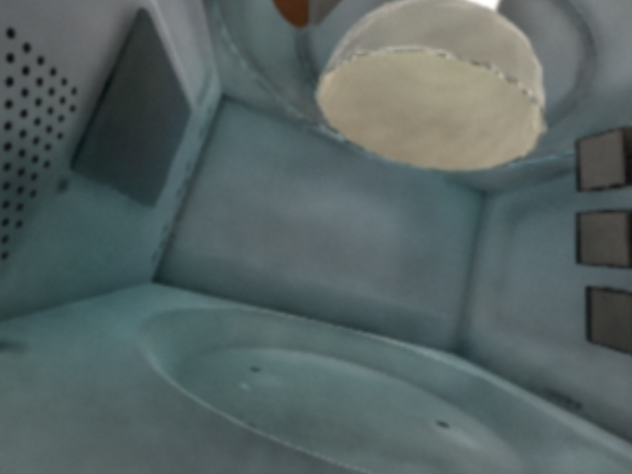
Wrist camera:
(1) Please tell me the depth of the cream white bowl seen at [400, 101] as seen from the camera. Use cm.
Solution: 18.9
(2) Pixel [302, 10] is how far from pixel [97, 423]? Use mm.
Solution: 124
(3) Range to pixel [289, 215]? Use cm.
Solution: 31.9
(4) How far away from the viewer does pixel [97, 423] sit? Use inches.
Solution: 3.2
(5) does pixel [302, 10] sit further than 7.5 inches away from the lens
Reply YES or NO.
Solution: NO
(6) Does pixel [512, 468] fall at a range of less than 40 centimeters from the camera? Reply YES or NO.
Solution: YES
